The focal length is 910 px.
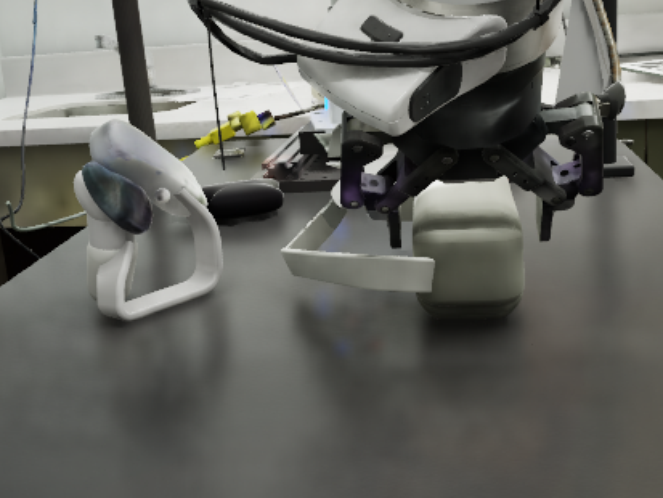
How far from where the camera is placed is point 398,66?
1.255 ft

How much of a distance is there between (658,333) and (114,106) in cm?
168.1

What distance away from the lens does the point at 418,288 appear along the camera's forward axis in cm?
55.2

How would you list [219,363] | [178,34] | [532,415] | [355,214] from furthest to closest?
[178,34], [355,214], [219,363], [532,415]

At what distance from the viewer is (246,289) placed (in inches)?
26.75

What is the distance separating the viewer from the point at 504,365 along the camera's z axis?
51.2cm

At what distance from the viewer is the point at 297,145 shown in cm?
110.8

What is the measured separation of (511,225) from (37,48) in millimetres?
1968

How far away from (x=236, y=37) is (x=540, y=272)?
1.61m

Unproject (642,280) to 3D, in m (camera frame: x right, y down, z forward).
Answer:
(0.217, 0.022, 0.634)

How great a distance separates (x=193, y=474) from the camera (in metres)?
0.42

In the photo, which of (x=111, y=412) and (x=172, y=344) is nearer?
(x=111, y=412)

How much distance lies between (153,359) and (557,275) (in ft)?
0.97

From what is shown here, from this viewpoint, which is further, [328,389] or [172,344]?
[172,344]

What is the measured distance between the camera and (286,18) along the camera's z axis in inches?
82.85

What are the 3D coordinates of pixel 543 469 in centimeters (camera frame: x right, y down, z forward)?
(9.3, 9.7, 40.2)

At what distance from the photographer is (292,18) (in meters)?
2.10

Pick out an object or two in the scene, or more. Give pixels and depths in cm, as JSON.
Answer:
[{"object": "hand controller", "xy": [113, 201], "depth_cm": 61.4}, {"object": "headset", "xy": [472, 265], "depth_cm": 54.8}]
